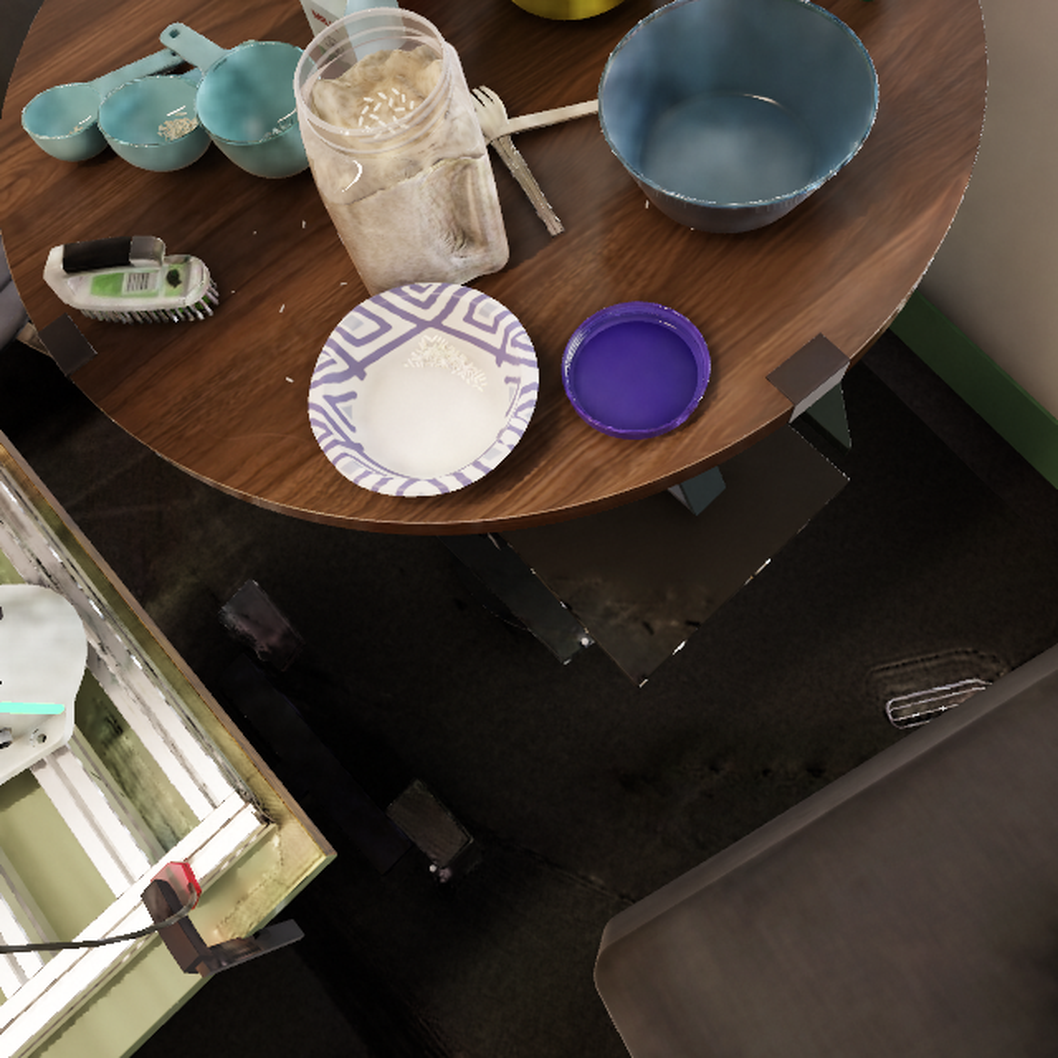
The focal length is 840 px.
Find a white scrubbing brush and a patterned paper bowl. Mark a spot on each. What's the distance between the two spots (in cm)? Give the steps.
White scrubbing brush: at (176, 285), depth: about 58.2 cm
Patterned paper bowl: at (443, 386), depth: about 56.5 cm
Gap across the image: about 20.0 cm
Depth gap = 58.2 - 56.5 = 1.7 cm
Total distance = sqrt(gap across the image^2 + depth gap^2) = sqrt(20.0^2 + 1.7^2) = 20.1 cm
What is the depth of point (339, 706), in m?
1.603
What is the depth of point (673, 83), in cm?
59.8
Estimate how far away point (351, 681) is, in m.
1.615
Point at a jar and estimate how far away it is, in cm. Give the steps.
Location: (387, 149)
Edge pixels: (350, 13), (408, 178)
Apparent span = sqrt((408 - 350)^2 + (178 - 13)^2) = 175 px
Real span: about 10.2 cm
Distance = focal length * real span / apparent span = 840 * 10.2 / 175 = 49.0 cm
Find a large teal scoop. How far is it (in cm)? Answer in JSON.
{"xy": [258, 123], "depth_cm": 64.7}
